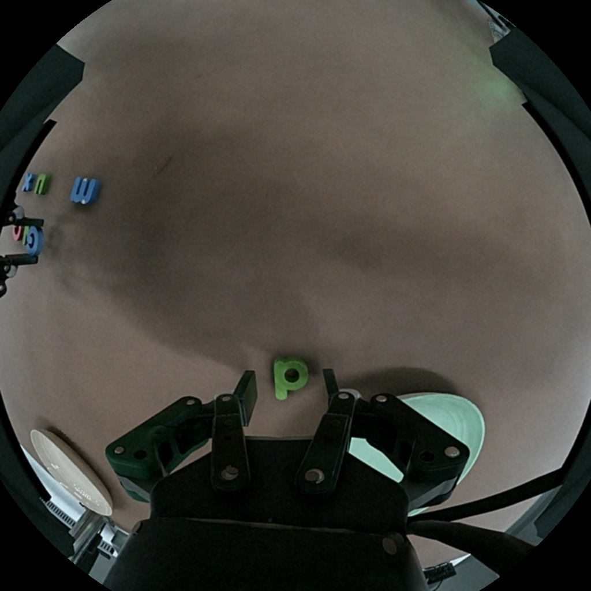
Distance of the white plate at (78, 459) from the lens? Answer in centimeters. The estimated depth of the white plate at (78, 459) from the camera is 18.9 cm.
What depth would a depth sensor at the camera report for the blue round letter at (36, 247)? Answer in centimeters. Relative to the camera, the blue round letter at (36, 247) sits at a depth of 13.4 cm.
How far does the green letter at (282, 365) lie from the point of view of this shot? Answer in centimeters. Looking through the camera, the green letter at (282, 365) is about 16.4 cm away.
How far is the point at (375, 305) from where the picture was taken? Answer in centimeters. The camera sees the point at (375, 305) at a depth of 16.6 cm.
